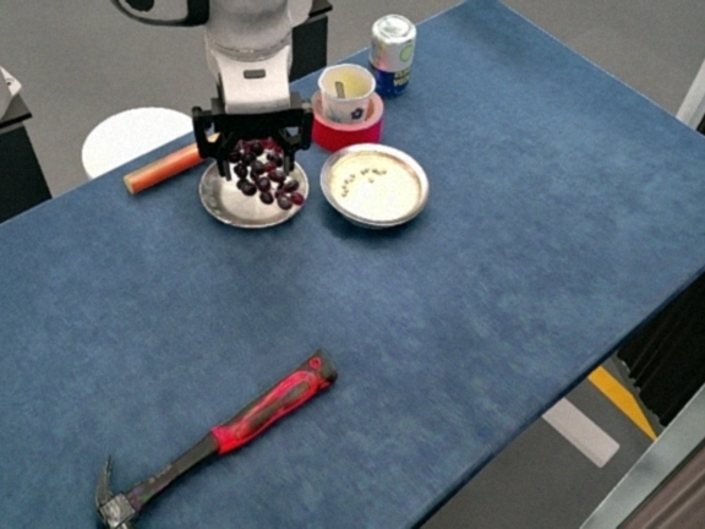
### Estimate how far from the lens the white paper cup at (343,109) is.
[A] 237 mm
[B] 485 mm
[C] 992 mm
C

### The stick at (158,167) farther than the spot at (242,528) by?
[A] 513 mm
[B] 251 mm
B

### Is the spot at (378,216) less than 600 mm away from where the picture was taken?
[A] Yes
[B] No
B

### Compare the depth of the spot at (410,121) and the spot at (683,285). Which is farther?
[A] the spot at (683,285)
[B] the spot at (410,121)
B

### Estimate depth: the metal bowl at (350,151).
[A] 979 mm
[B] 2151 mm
A

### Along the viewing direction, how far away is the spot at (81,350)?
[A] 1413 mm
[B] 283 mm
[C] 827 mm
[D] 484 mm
C

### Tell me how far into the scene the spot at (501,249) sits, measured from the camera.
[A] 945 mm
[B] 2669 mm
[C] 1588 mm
A

